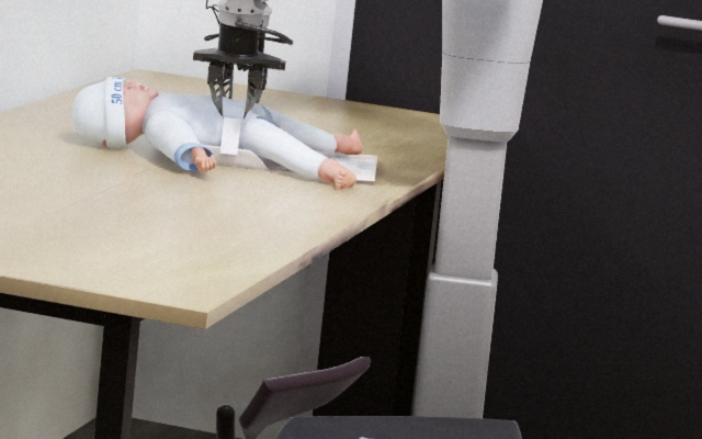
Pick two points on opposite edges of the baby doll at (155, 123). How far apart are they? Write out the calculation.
Actual span ≈ 27.0 cm
Endpoints: (72, 106), (221, 137)
Apparent span = √((221 - 72)² + (137 - 106)²) = 152 px
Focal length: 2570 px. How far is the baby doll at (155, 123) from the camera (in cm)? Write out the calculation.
Depth = focal length · actual span / apparent span = 2570 · 27.0 / 152 = 456.5 cm
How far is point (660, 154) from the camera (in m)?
5.144
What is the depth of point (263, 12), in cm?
456.1
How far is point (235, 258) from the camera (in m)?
3.804
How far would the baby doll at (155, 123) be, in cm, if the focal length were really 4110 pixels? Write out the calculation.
Depth = focal length · actual span / apparent span = 4110 · 27.0 / 152 = 730.1 cm
